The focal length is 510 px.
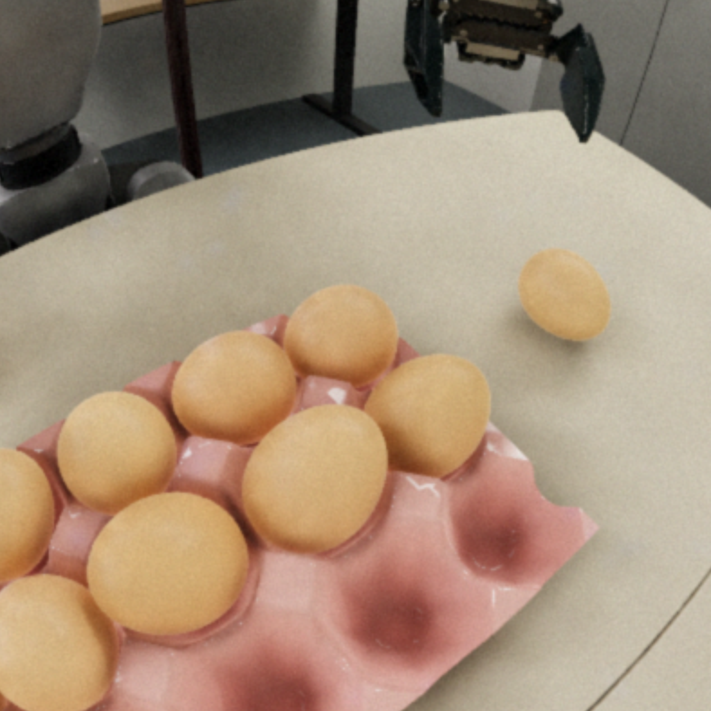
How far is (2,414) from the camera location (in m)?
0.21

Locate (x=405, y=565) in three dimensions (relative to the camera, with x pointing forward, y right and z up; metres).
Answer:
(0.159, 0.016, -0.069)

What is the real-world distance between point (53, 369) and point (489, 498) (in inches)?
8.58

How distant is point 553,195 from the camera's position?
1.225ft

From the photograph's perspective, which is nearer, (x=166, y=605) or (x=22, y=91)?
(x=166, y=605)

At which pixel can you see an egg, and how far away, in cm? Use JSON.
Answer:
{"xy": [20, 643], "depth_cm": 9.4}

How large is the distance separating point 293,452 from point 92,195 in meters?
0.46

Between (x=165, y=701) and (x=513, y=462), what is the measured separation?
0.447 feet

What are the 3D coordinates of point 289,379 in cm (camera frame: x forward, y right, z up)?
(17.7, -2.3, -0.8)

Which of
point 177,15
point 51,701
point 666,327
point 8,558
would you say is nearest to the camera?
point 51,701

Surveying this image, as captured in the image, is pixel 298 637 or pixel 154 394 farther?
pixel 154 394

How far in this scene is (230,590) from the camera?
12.7 cm

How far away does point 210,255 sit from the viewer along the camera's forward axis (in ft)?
0.97

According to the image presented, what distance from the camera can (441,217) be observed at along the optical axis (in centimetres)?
33.6

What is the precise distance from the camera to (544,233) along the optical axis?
33.4 cm

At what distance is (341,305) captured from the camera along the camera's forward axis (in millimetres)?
185

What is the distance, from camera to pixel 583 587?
17.4 centimetres

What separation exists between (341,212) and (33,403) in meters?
0.22
